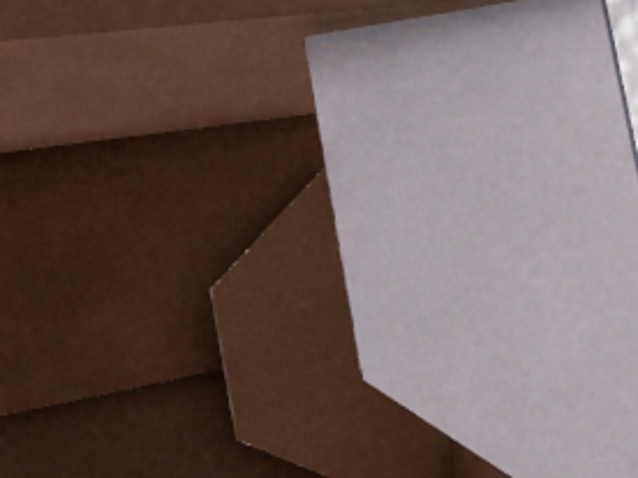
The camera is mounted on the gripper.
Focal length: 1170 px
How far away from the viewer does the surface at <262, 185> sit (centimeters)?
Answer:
40.4 cm
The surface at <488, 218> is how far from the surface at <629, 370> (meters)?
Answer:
0.049 m
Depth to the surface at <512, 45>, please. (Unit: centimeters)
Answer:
27.0 cm
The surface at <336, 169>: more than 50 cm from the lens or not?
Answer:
No
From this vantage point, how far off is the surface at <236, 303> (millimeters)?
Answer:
375 mm
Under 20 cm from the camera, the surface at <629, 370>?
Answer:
No
